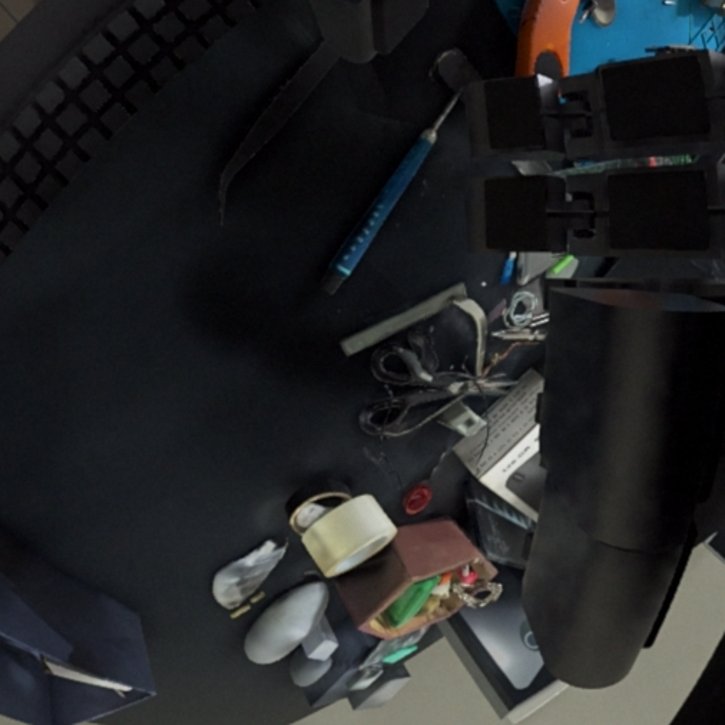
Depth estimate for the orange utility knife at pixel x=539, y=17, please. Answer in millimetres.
around 168 mm

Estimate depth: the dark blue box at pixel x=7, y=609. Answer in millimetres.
around 179 mm

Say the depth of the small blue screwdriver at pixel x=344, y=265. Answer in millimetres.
around 211 mm

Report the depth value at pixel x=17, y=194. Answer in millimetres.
around 203 mm

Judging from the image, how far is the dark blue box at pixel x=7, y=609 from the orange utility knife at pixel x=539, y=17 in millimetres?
around 411 mm

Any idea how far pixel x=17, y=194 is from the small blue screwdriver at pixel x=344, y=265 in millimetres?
around 195 mm

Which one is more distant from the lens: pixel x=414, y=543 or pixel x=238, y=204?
pixel x=414, y=543

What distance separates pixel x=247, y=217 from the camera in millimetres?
around 190 mm

